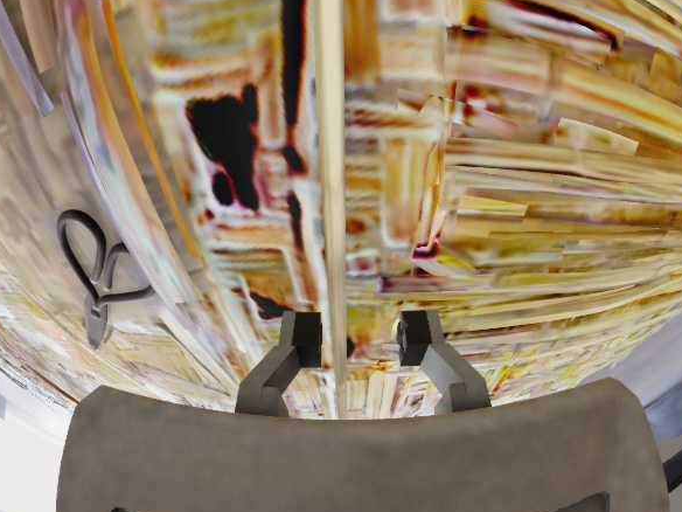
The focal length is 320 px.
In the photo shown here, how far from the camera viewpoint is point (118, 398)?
8.0cm

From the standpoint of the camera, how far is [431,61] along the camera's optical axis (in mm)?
86

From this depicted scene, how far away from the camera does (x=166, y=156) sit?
0.106 meters

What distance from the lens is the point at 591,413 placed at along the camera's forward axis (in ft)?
0.238

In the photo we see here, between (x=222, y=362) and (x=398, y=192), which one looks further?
(x=222, y=362)

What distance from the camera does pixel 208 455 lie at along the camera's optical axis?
0.235ft

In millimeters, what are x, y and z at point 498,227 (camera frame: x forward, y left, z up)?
(136, -73, 12)

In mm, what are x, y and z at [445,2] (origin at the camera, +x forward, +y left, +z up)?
(73, -33, 78)

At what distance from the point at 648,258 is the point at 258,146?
23.6 centimetres

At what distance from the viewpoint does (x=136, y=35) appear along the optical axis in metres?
0.072

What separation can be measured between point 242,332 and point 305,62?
0.157m

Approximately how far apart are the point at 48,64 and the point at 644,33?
0.236 m

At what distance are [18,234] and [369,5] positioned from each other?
23.6 cm

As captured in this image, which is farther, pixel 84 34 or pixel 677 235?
pixel 677 235

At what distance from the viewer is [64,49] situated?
0.189 ft

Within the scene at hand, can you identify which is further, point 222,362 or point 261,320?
point 222,362

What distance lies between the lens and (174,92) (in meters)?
0.090
